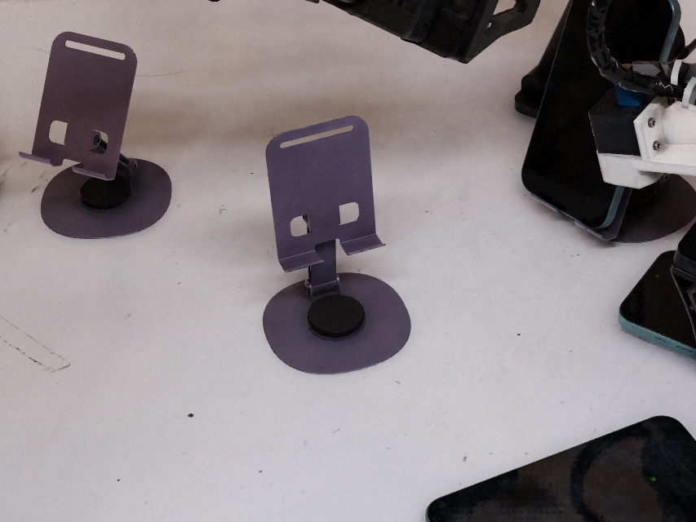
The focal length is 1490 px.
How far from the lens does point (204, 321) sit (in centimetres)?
86.7

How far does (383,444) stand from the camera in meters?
0.788

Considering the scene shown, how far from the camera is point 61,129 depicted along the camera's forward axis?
40.25 inches

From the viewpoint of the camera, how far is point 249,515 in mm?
755

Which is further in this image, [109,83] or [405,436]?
[109,83]

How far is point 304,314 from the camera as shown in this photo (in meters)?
0.866

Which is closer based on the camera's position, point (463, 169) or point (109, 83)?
point (109, 83)

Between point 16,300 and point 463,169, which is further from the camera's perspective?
point 463,169

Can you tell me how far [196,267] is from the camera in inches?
35.61

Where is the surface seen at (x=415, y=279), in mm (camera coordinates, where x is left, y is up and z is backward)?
(-40, -11, -888)

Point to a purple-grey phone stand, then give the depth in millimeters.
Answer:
[300, 174], 802 millimeters

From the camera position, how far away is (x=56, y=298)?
0.889 m

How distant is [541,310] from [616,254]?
0.069 metres

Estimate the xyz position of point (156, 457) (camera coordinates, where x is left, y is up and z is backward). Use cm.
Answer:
(10.1, -10.4, -78.8)

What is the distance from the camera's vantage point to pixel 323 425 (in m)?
0.801

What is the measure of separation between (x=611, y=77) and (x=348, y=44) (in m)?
0.360

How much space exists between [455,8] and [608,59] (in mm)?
82

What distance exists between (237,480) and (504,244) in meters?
0.239
